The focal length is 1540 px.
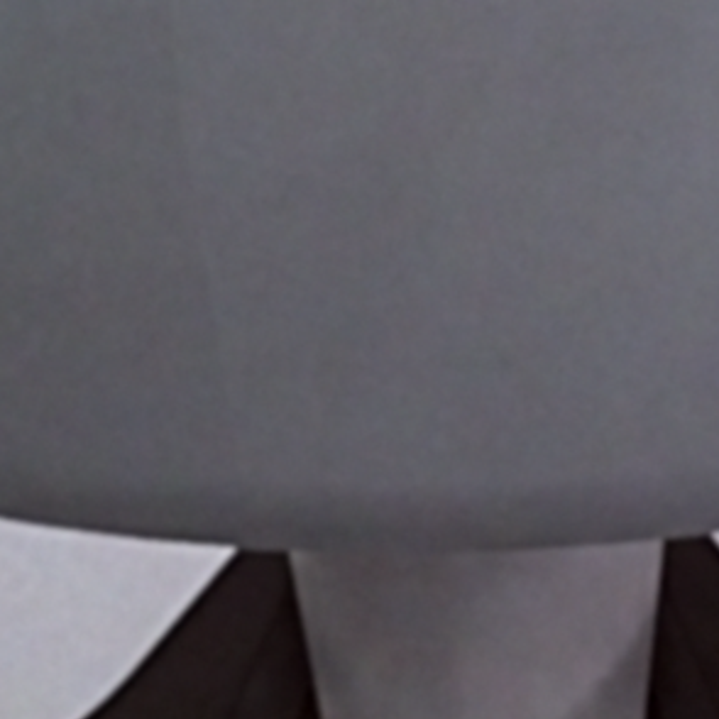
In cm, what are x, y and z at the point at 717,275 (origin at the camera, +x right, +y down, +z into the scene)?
(0.7, -0.2, 3.1)

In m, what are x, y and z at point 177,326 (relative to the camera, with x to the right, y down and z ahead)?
(-0.004, -0.001, 0.032)

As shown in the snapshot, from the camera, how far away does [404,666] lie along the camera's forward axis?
0.090 metres

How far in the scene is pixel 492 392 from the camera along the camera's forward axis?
0.107ft

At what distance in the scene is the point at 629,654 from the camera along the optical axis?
93 millimetres

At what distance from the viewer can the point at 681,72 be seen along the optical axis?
28 millimetres

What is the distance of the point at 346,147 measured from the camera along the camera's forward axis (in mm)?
29

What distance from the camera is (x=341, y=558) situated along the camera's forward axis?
87 millimetres

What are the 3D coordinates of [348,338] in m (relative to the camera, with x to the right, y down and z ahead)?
(0.000, 0.000, 0.032)

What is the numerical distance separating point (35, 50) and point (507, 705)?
68mm

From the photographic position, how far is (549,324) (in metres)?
0.031

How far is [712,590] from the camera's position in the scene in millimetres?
93

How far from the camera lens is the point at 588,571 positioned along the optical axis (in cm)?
8.4
